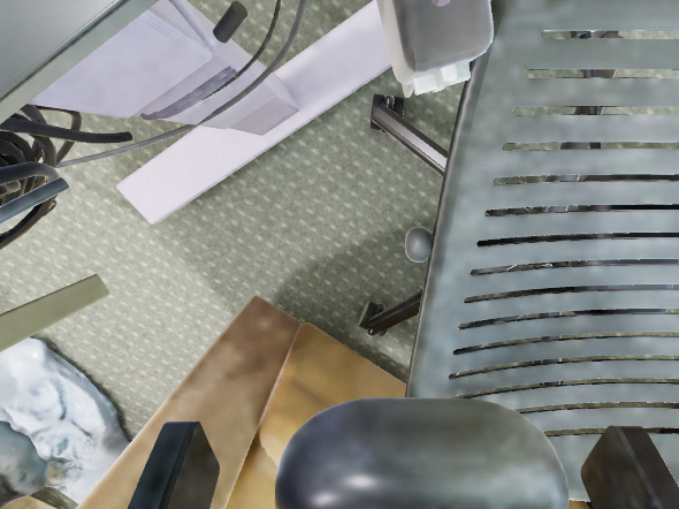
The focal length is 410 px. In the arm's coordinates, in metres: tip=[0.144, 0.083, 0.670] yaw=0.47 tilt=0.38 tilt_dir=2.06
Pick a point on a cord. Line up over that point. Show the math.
Cord: at (10, 213)
Spot straight below the gripper: (374, 183)
Error right in the picture ~ -0.140 m
Error up in the picture ~ 0.036 m (measured in the arm's xy plane; from this camera angle, the point appears below the landing spot)
Picture right, in the arm's axes = (cos(yaw), sin(yaw)) = (cos(0.47), sin(0.47)) = (0.892, 0.453)
Picture up, in the arm's axes = (-sin(yaw), cos(yaw)) = (-0.453, 0.892)
Move = error right * picture right + error up * picture up = -0.140 * (0.892, 0.453) + 0.036 * (-0.453, 0.892) = (-0.141, -0.031) m
Goal = tip + move = (0.144, 0.083) + (-0.141, -0.031) = (0.003, 0.052) m
Length of the move = sqrt((-0.141)**2 + (-0.031)**2) = 0.144 m
Lined up already (within 0.02 m)? 0.144 >= 0.02, so no
